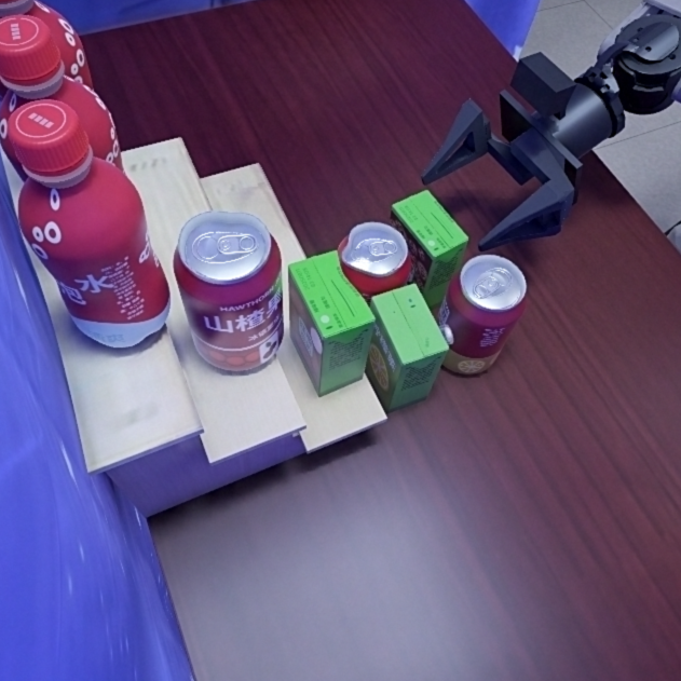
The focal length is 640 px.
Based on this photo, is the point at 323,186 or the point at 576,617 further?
the point at 323,186

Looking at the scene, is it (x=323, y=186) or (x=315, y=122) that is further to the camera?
(x=315, y=122)

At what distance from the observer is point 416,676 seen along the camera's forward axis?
0.49 m

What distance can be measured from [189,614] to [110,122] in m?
0.36

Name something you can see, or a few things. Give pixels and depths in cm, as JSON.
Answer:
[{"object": "red bottle", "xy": [90, 217], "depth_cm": 30.2}, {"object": "small green juice box", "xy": [410, 367], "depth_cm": 50.2}, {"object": "green drink carton", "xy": [315, 316], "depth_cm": 43.8}, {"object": "red can", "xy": [242, 248], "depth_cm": 38.3}]

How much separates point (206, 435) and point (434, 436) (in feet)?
0.72

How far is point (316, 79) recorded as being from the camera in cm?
79.0

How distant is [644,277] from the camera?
673 millimetres

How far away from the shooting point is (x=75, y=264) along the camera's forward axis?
1.035 ft

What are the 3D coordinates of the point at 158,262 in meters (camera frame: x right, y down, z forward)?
(-0.106, -0.045, 0.376)

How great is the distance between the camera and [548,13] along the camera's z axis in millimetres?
2092

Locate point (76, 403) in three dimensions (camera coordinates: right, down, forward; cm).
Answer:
(-15.6, 3.7, 38.6)

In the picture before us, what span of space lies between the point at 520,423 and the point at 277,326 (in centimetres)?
26.6

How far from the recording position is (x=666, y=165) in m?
1.78

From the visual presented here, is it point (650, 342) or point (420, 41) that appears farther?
point (420, 41)

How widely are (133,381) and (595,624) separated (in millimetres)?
398

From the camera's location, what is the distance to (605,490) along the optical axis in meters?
0.56

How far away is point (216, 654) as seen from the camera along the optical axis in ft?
1.59
